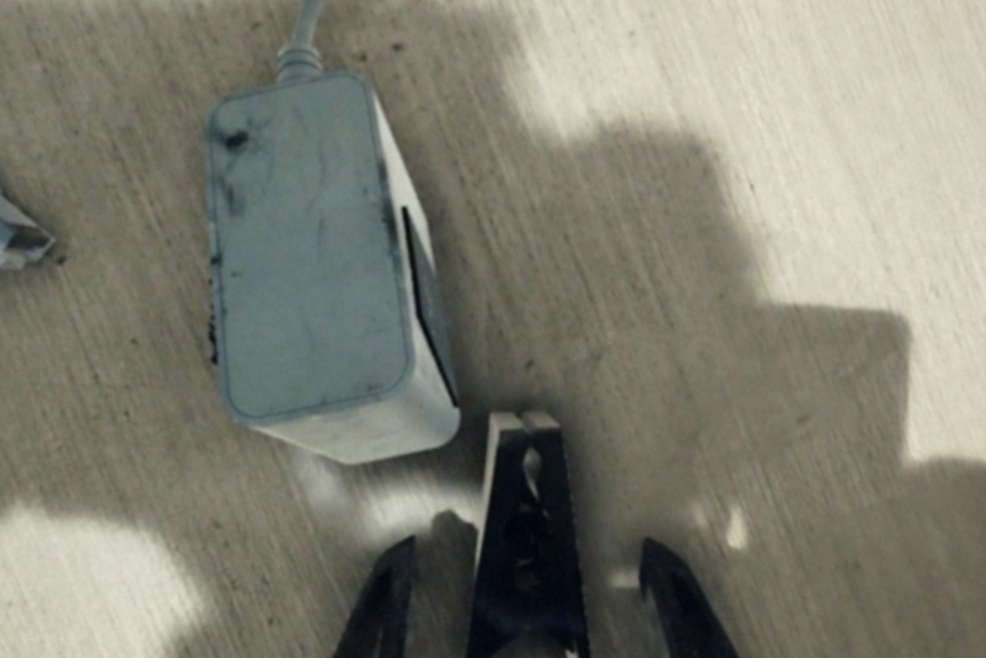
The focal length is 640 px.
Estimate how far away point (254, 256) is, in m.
0.092
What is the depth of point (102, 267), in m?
0.143
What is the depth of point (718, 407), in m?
0.144
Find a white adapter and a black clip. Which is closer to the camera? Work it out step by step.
White adapter: at (296, 257), depth ≈ 9.2 cm
Black clip: at (514, 607), depth ≈ 12.6 cm
Depths: 9.2 < 12.6
Closer to the camera: white adapter
